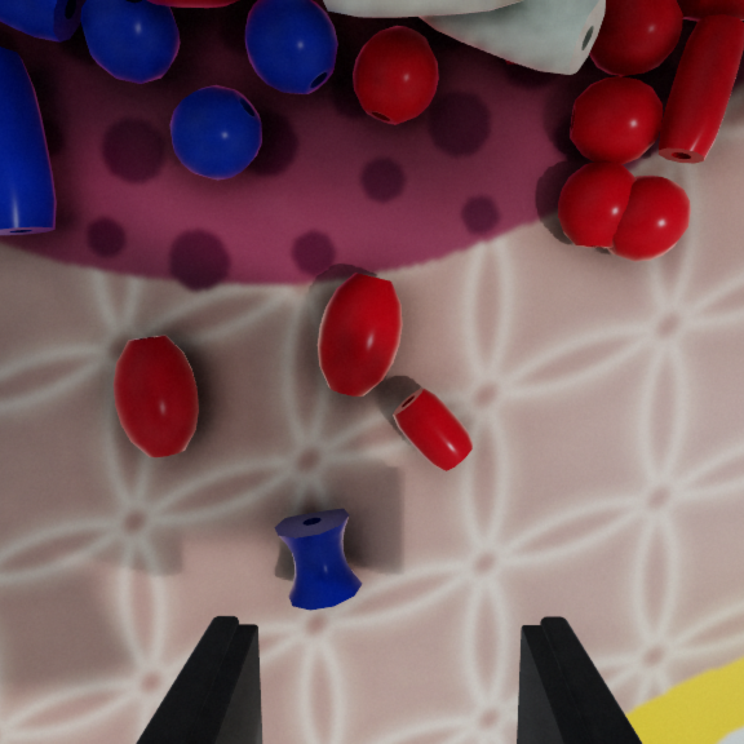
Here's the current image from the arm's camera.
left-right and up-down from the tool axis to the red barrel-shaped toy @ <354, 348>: 0.01 metres to the left and 0.05 metres up
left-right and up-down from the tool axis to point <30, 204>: 0.07 metres to the left and 0.08 metres up
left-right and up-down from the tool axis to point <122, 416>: 0.05 metres to the left and 0.04 metres up
